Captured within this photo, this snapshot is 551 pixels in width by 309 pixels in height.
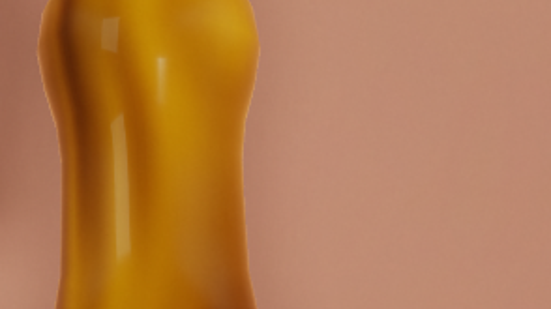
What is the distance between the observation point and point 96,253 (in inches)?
4.00

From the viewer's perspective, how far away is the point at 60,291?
10.4 centimetres

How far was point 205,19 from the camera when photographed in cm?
10.4

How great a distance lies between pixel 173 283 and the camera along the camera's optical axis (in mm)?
100

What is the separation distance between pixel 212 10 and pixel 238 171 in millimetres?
12

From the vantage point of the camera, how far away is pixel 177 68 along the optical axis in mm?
103

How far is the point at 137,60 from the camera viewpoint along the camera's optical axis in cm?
10.3

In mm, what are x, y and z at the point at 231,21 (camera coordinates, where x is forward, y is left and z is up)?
(106, 3, 10)

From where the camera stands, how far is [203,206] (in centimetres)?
10.3

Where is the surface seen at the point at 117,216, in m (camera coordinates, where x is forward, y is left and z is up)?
(0.102, 0.011, -0.004)

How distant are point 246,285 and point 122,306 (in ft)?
0.033

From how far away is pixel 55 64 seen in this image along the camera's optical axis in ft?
0.347

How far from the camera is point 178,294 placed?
0.100 metres

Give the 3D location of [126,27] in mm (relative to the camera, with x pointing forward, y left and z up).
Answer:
(103, 11, 9)
